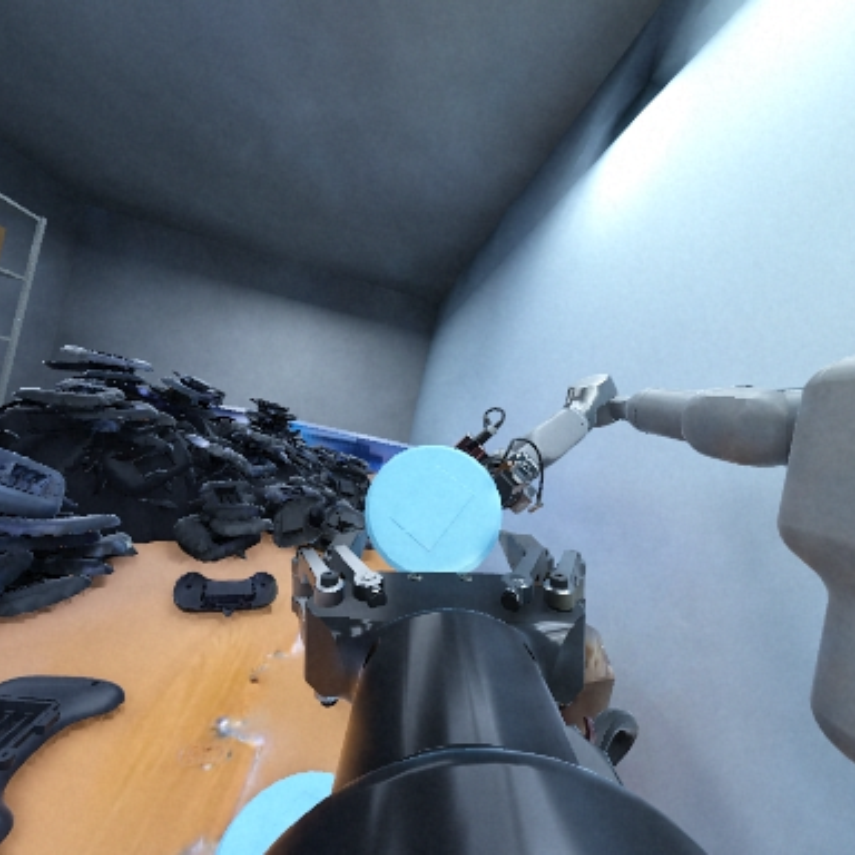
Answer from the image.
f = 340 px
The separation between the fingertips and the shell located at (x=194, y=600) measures 39 centimeters.
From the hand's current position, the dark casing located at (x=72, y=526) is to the left.
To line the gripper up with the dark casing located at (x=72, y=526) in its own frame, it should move 39 centimeters left and 4 centimeters down.
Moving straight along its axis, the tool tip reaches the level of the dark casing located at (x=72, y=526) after 14 centimeters.
